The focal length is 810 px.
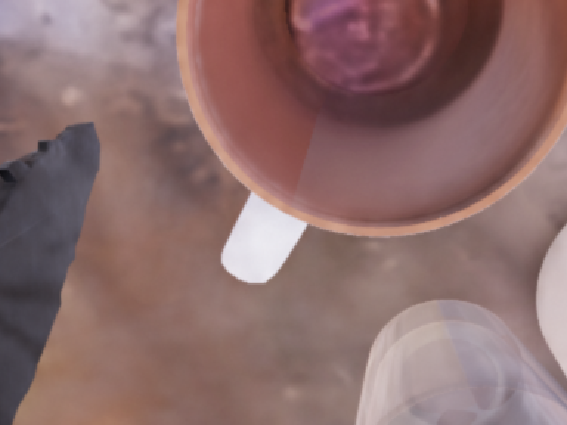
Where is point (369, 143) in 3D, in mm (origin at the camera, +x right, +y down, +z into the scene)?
(25, -20, 238)

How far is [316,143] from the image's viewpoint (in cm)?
22.4

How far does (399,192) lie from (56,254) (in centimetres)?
10.4

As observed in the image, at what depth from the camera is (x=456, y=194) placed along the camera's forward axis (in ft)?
0.583

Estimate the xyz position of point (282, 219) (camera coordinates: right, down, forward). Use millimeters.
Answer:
(0, 2, 192)

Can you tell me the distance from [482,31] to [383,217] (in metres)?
0.099

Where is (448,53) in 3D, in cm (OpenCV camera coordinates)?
(5.1, -4.9, 25.1)

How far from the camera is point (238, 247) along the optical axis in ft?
0.661

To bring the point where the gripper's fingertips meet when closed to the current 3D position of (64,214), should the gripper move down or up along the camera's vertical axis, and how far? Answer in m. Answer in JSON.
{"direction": "down", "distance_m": 0.019}

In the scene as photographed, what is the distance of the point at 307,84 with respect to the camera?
258 mm

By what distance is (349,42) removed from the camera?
9.95 inches

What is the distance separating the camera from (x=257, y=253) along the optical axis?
199mm

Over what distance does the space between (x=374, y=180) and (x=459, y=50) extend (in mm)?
71

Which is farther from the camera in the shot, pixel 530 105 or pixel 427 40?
pixel 427 40

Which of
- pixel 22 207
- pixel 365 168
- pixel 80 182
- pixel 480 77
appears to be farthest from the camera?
pixel 480 77

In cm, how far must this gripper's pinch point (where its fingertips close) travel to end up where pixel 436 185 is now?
5.8

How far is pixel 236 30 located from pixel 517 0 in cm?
7.6

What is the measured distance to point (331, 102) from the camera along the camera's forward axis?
0.259m

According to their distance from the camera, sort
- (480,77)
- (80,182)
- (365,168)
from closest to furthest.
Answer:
(80,182), (365,168), (480,77)

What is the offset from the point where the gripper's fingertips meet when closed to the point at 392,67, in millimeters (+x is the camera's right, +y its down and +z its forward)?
(16, -27, 118)

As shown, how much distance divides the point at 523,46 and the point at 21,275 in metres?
0.153

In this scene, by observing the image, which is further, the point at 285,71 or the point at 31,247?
the point at 285,71

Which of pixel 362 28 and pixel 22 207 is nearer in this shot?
pixel 22 207

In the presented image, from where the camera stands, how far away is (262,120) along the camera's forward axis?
20.8 cm

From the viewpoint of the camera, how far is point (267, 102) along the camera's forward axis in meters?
0.225

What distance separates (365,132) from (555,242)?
3.04 inches

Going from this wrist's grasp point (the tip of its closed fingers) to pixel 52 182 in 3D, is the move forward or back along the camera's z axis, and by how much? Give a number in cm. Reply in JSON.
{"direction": "back", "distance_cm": 3.1}
